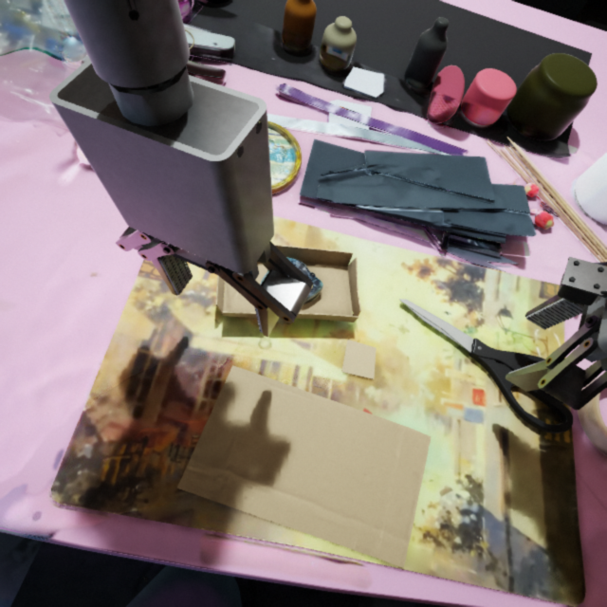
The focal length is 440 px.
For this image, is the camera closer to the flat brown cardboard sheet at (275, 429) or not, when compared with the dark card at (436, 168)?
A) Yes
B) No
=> A) Yes
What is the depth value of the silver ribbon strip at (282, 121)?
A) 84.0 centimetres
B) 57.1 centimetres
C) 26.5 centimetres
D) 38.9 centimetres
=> B) 57.1 centimetres
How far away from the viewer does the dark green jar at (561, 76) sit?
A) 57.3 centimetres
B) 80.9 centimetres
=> A) 57.3 centimetres
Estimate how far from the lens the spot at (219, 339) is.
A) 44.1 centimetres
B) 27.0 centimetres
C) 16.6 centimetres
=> A) 44.1 centimetres
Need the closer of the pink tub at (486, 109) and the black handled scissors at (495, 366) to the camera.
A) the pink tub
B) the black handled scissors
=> B) the black handled scissors
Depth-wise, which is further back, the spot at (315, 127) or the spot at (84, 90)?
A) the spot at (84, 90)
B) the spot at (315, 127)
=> B) the spot at (315, 127)
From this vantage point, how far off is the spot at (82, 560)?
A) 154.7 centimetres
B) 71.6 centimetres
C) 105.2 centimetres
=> B) 71.6 centimetres
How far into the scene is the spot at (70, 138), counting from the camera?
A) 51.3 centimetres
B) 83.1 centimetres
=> A) 51.3 centimetres
